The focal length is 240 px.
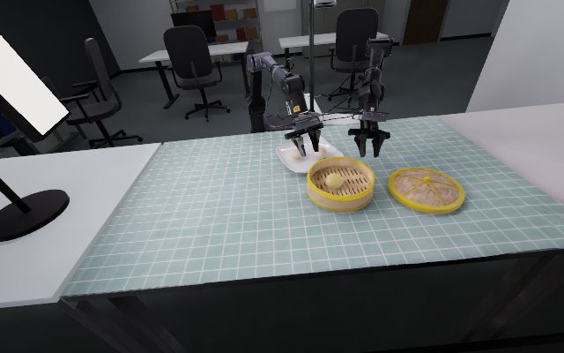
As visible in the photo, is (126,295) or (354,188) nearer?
(126,295)

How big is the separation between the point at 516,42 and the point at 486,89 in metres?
0.324

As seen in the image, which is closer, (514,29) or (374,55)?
(374,55)

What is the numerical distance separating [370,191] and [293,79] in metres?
0.422

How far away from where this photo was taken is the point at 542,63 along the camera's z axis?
54.91 inches

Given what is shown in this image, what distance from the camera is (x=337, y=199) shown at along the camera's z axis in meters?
0.720

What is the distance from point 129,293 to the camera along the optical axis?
0.613 meters

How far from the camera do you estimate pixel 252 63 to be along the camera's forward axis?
906 millimetres

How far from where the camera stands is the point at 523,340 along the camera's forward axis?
100.2 cm

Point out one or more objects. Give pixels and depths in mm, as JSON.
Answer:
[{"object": "bamboo steamer lid", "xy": [426, 184], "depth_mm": 768}]

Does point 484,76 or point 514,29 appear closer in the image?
point 514,29

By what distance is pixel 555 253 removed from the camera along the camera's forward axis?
0.613 metres

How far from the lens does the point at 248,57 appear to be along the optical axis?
0.923 metres

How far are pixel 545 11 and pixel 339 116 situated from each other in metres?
1.287

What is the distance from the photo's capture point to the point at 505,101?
1642mm

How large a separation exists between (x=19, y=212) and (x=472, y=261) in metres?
1.447

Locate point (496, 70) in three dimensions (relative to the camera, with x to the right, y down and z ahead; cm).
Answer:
(150.6, -74.5, 168.4)

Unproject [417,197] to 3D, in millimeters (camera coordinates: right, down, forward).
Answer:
(419, 64, 744)
